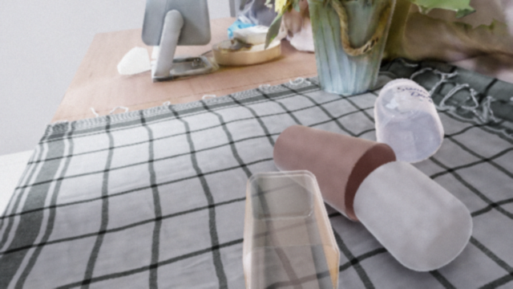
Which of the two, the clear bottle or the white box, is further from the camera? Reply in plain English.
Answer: The more distant is the white box.
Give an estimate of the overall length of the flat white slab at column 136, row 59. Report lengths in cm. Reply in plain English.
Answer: It's 7.7 cm long.
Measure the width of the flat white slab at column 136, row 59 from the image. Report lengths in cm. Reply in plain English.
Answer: About 5.5 cm.
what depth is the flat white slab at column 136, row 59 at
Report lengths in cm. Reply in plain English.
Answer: Close to 81.3 cm.
